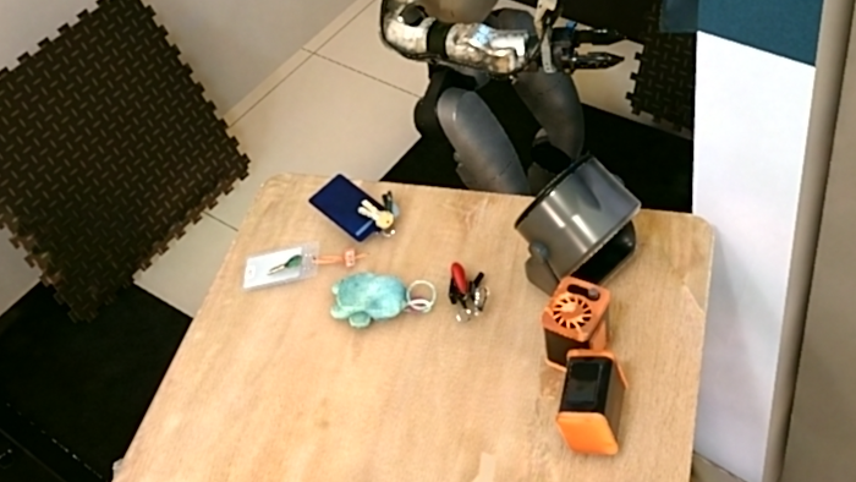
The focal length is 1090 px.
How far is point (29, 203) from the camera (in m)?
2.413
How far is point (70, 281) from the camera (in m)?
2.484
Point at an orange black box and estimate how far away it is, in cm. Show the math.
Position in the image: (603, 389)
Endpoints: (583, 452), (599, 350)
Span in the image = √((599 − 583)² + (452 − 350)²) = 103 px
Physical span ≈ 12.2 cm
Distance from the camera = focal length × physical span / span in the image = 1090 × 12.2 / 103 = 129.1 cm
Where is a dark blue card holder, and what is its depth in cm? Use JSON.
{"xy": [343, 196], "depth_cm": 162.5}
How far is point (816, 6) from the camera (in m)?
1.203
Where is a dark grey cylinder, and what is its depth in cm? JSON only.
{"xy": [579, 240], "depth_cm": 137.6}
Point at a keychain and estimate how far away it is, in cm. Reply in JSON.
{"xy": [278, 266], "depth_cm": 157.3}
